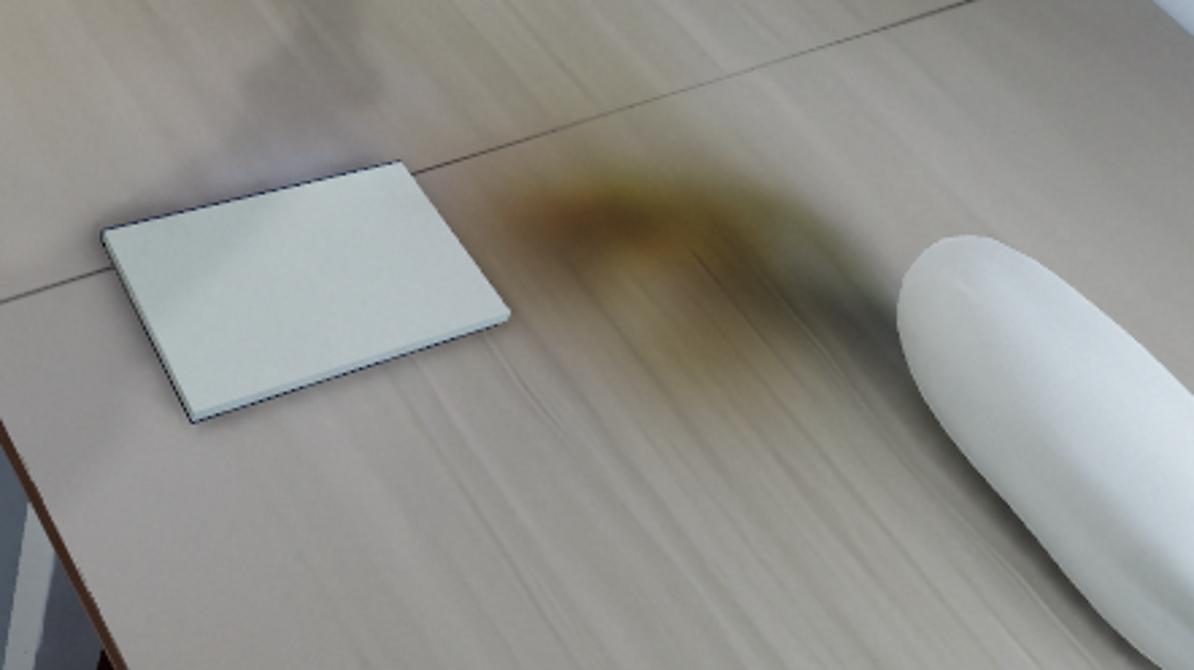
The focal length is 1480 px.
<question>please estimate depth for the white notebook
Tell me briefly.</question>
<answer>The camera is 905 millimeters from the white notebook.</answer>
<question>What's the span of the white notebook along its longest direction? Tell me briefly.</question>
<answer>Looks like 213 millimeters.</answer>
